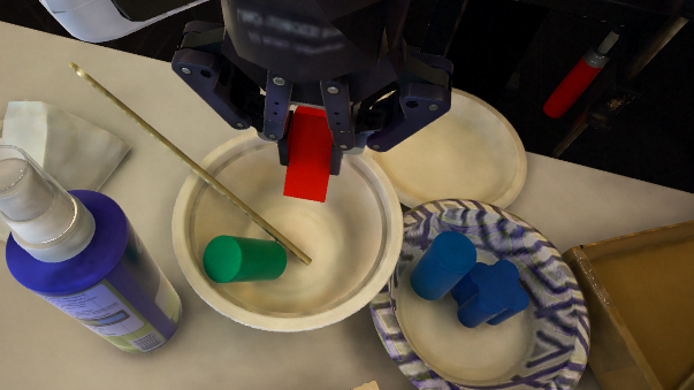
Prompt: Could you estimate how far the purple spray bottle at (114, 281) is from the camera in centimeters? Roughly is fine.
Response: About 19 cm

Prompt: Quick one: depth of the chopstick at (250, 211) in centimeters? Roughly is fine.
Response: About 31 cm

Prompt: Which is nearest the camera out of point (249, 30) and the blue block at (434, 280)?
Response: Point (249, 30)

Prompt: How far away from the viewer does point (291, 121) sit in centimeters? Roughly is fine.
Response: About 26 cm

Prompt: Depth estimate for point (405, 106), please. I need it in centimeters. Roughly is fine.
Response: About 20 cm

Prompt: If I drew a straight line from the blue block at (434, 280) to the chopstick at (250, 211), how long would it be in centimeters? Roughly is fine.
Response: About 14 cm

